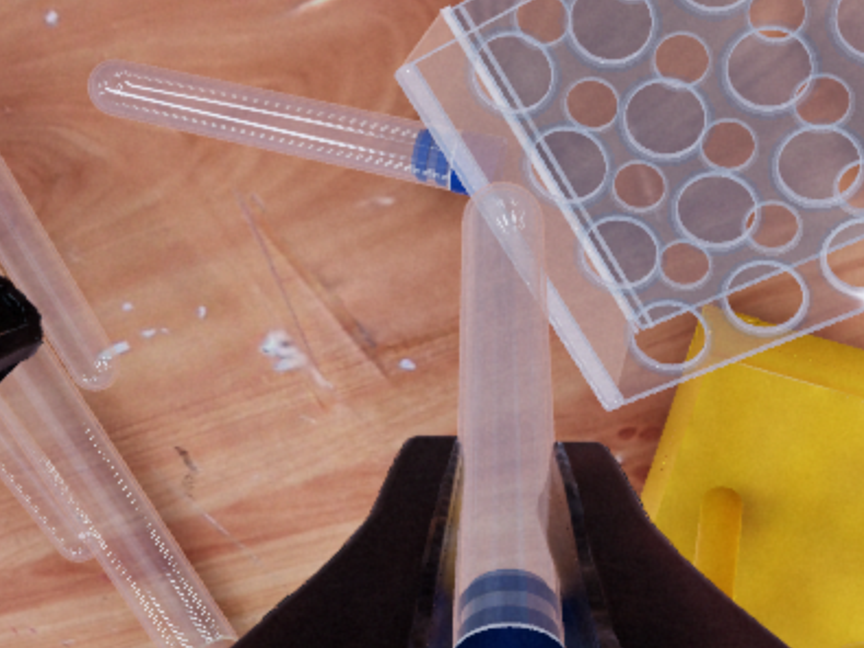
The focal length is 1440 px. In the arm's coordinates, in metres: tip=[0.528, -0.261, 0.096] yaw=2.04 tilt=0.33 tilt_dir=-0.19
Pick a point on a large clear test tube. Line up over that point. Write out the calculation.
Large clear test tube: at (73, 467)
Where the gripper would land: (608, 214)
Offset right in the picture ≈ -0.123 m
Offset up in the picture ≈ -0.086 m
Picture right, in the arm's axes = (cos(yaw), sin(yaw)) = (cos(2.04), sin(2.04)) = (-0.452, 0.892)
Picture up, in the arm's axes = (-sin(yaw), cos(yaw)) = (-0.892, -0.452)
Move = offset right × picture right + offset up × picture up = -0.123 × (-0.452, 0.892) + (-0.086) × (-0.892, -0.452) = (0.132, -0.071) m
Target = tip + move = (0.528, -0.261) + (0.132, -0.071) = (0.660, -0.332) m
Distance to move = √(0.132² + (-0.071)²) = 0.150 m
Lined up before the move (within 0.02 m)? 0.150 ≥ 0.02, so no
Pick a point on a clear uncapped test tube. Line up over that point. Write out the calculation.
Clear uncapped test tube: at (82, 344)
Where the gripper would land: (608, 214)
Offset right in the picture ≈ -0.119 m
Offset up in the picture ≈ -0.056 m
Picture right, in the arm's axes = (cos(yaw), sin(yaw)) = (cos(2.04), sin(2.04)) = (-0.452, 0.892)
Picture up, in the arm's axes = (-sin(yaw), cos(yaw)) = (-0.892, -0.452)
Move = offset right × picture right + offset up × picture up = -0.119 × (-0.452, 0.892) + (-0.056) × (-0.892, -0.452) = (0.104, -0.081) m
Target = tip + move = (0.528, -0.261) + (0.104, -0.081) = (0.632, -0.342) m
Distance to move = √(0.104² + (-0.081)²) = 0.132 m
Lined up before the move (within 0.02 m)? 0.132 ≥ 0.02, so no
